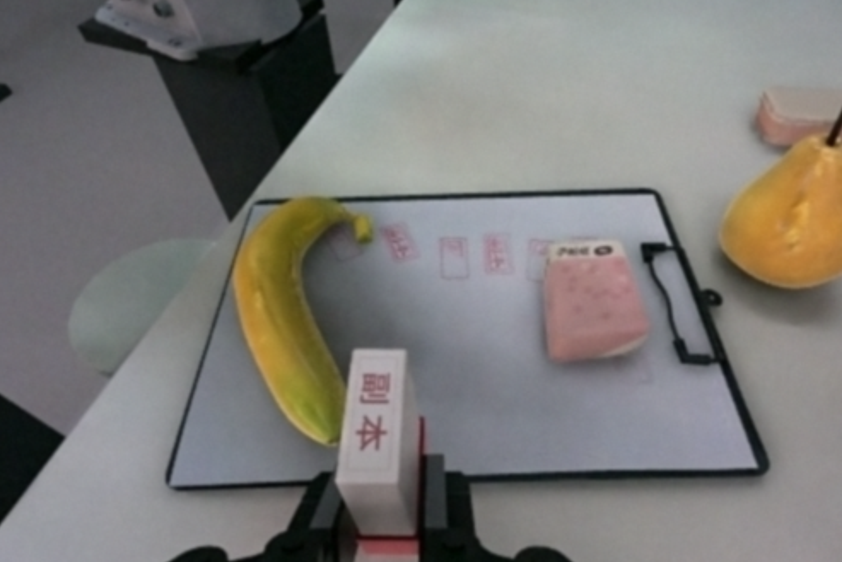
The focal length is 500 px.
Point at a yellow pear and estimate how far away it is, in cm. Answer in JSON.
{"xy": [769, 219], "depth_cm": 29.4}
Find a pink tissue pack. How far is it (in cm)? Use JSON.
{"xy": [586, 313], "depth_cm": 27.7}
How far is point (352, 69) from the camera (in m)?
0.502
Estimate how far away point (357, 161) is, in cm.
41.3
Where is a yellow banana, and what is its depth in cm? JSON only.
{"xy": [301, 356], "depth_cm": 25.5}
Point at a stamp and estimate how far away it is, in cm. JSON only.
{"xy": [383, 405], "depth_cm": 11.1}
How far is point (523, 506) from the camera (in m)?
0.248
